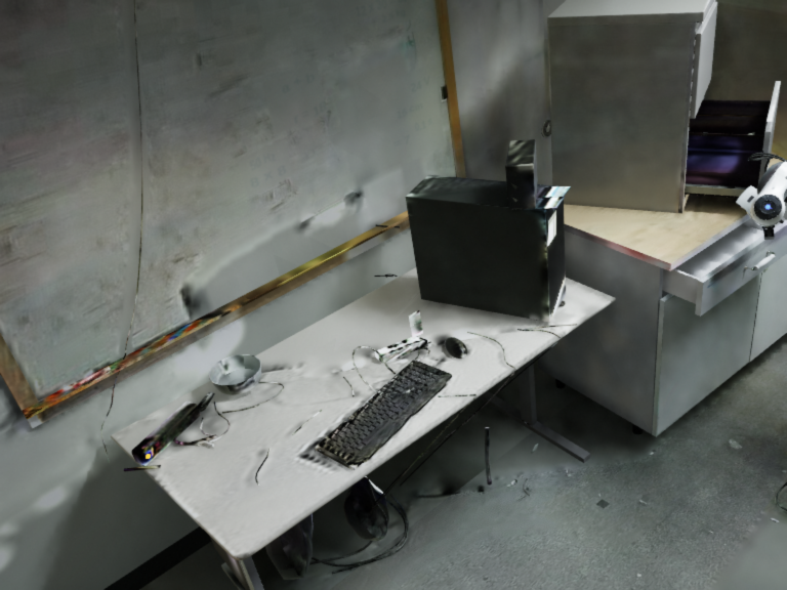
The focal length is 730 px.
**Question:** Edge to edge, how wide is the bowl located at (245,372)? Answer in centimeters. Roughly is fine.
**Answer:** 18 centimetres

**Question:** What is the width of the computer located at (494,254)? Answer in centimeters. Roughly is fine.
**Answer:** 52 centimetres

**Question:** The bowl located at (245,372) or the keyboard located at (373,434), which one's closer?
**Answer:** the keyboard

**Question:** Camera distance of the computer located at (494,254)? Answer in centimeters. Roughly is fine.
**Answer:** 241 centimetres

